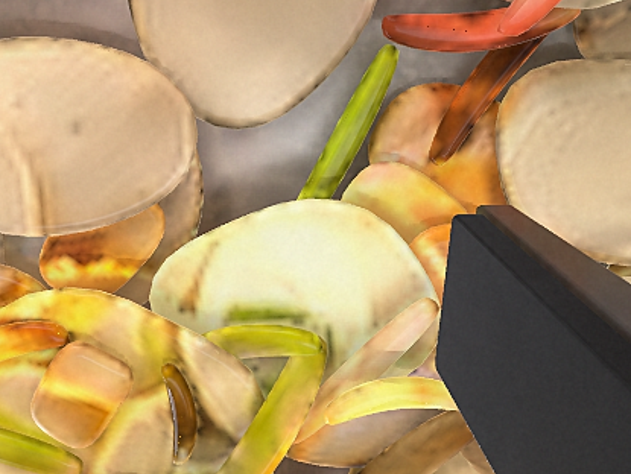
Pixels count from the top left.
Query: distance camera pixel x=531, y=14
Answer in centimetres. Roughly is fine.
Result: 13 cm
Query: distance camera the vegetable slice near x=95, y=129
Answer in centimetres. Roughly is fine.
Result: 13 cm
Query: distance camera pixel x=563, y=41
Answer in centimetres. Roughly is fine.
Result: 14 cm
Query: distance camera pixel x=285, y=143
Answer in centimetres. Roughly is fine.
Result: 15 cm
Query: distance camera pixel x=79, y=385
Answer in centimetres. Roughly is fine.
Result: 14 cm
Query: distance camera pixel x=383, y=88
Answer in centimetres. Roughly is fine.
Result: 14 cm
